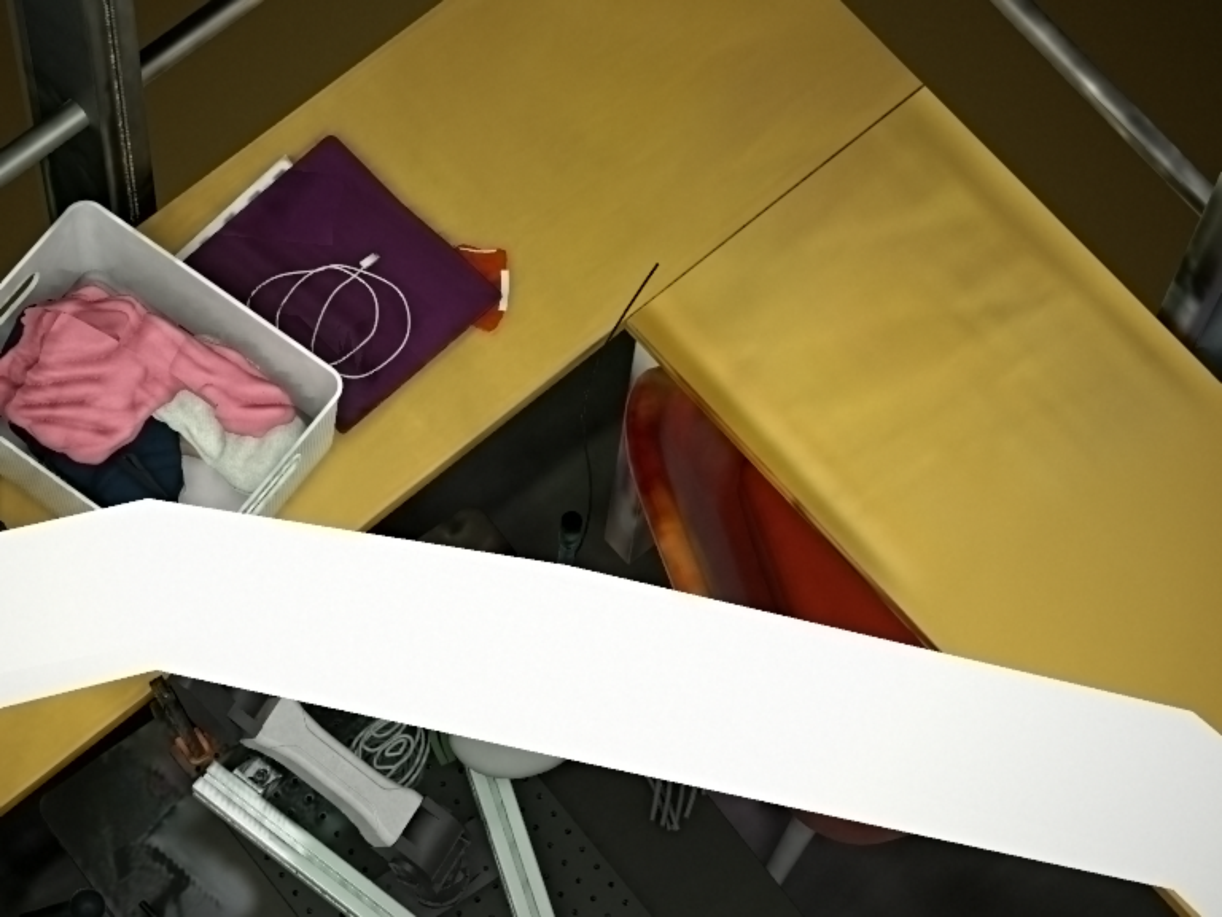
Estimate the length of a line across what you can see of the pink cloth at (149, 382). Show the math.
True span ≈ 15.7 cm
Opposite edges: (114, 451), (179, 326)
Span in pixels = √((179 - 114)² + (451 - 326)²) = 141 px
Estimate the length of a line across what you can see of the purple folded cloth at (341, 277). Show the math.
True span ≈ 30.8 cm
Opposite edges: (254, 183), (423, 366)
Span in pixels = √((423 - 254)² + (366 - 183)²) = 249 px
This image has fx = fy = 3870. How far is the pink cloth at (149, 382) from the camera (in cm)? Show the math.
Distance from the camera = focal length × true span / span in pixels = 3870 × 15.7 / 141 = 430.9 cm
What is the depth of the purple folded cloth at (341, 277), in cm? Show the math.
Distance from the camera = focal length × true span / span in pixels = 3870 × 30.8 / 249 = 478.7 cm
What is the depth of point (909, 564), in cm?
443.7
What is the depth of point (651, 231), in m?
4.58
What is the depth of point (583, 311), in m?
4.54
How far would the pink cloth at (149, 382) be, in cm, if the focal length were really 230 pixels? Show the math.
Distance from the camera = focal length × true span / span in pixels = 230 × 15.7 / 141 = 25.6 cm
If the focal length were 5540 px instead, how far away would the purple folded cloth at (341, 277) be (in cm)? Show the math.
Distance from the camera = focal length × true span / span in pixels = 5540 × 30.8 / 249 = 685.3 cm
